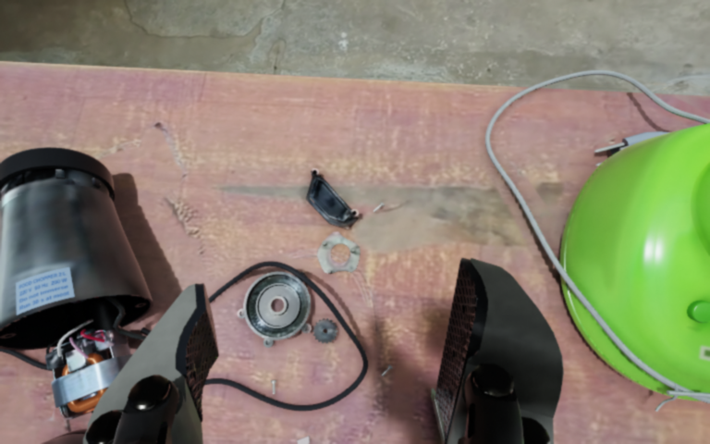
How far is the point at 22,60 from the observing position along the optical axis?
1210mm

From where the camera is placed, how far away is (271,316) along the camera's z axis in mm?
337

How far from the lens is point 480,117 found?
386 millimetres

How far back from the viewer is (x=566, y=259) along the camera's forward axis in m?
0.323

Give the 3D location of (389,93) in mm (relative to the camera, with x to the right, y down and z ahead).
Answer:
(35, -131, 393)

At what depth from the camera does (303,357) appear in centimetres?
33.2

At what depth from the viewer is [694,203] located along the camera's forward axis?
260mm

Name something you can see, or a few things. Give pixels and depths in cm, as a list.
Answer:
- bare electric motor (68,363): 29.5 cm
- grey ring plate (324,262): 35.0 cm
- black gearbox cover (261,318): 33.4 cm
- grey cord (558,266): 31.2 cm
- small black gear (326,338): 32.9 cm
- black hollow tray (342,213): 35.8 cm

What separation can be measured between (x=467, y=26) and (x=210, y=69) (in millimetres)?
823

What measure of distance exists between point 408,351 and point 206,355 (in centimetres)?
24.6

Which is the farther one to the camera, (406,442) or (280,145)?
(280,145)

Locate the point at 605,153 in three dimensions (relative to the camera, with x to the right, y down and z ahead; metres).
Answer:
(0.245, -0.067, 0.376)

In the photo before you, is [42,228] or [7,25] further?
[7,25]

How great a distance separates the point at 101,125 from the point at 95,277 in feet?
0.638

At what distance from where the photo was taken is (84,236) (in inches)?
11.14

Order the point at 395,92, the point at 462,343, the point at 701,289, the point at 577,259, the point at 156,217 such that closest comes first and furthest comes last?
the point at 462,343 → the point at 701,289 → the point at 577,259 → the point at 156,217 → the point at 395,92

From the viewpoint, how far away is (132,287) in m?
0.288

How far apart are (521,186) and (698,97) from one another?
0.210 metres
